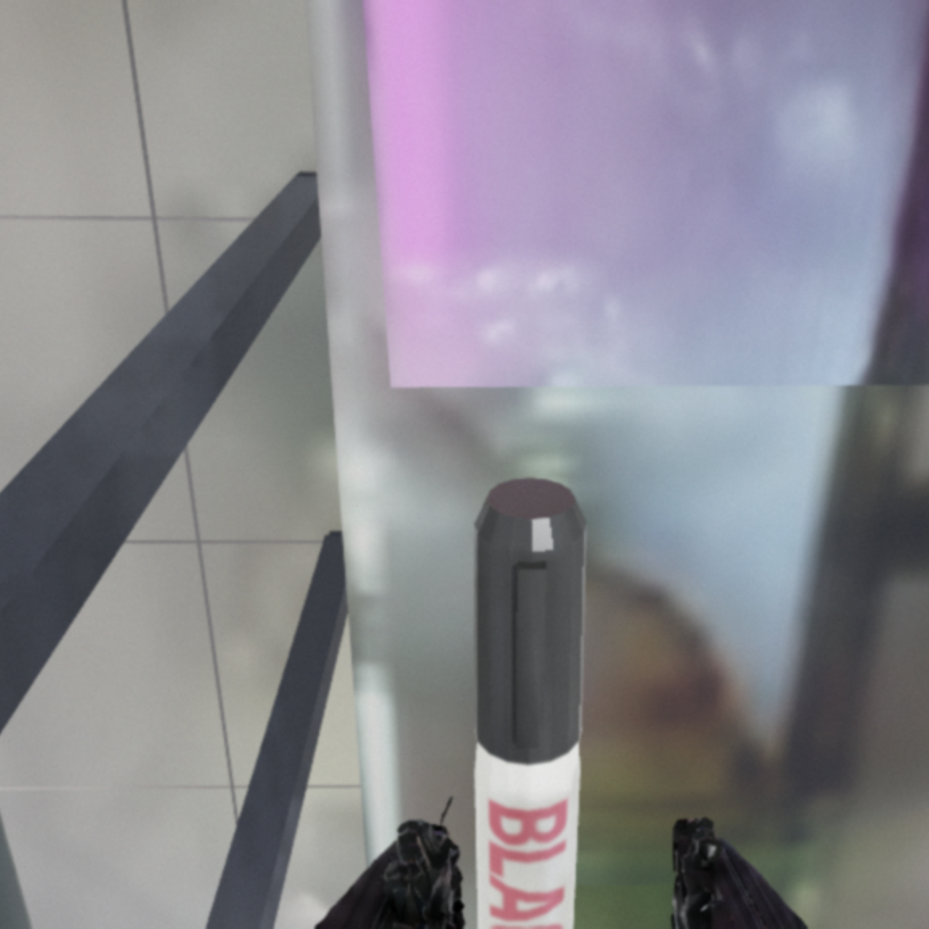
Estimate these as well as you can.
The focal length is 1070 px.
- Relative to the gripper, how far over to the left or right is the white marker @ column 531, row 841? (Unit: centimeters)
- left 0.3 cm
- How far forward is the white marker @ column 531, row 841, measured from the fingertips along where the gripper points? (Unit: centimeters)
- 0.7 cm
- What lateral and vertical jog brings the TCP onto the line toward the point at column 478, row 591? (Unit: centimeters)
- left 0.8 cm, then up 2.6 cm
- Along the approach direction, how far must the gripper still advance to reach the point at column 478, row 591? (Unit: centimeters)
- 0.8 cm
